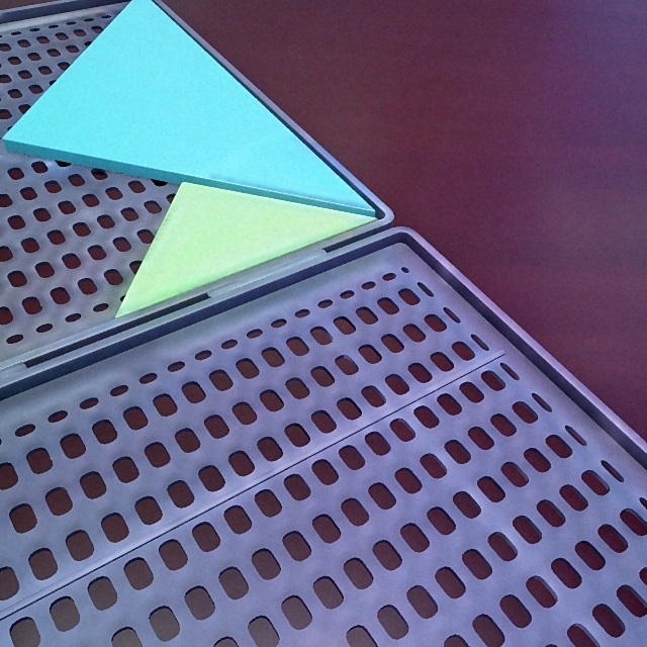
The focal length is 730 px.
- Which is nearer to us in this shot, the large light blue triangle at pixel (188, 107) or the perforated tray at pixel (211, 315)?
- the perforated tray
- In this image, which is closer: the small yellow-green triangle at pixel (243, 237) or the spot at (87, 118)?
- the small yellow-green triangle at pixel (243, 237)
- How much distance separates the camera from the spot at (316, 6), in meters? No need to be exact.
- 0.27 m
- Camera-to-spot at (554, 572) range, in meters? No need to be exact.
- 0.12 m
